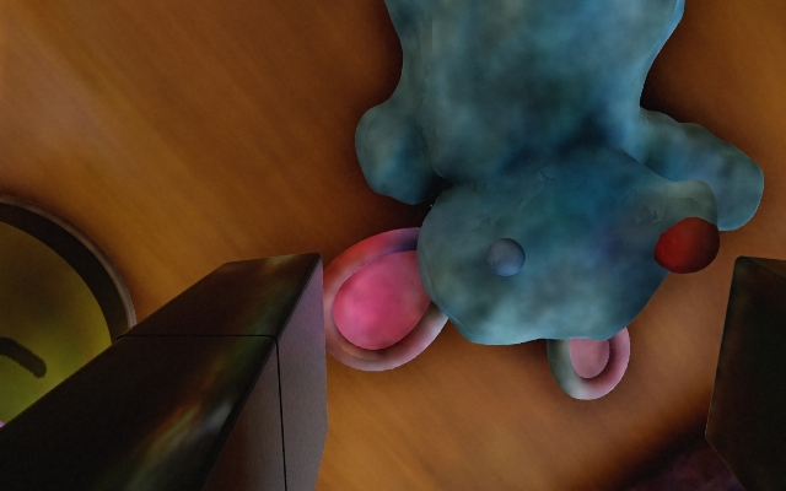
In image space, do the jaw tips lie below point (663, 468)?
No.
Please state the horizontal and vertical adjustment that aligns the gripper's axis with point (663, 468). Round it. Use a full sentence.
The gripper is lined up with point (663, 468) once it moves 3 cm right and 3 cm down.
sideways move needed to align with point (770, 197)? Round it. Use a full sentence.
Seen from the wrist camera, point (770, 197) is offset from the fingertips by 4 cm right.
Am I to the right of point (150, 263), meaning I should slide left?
Yes.
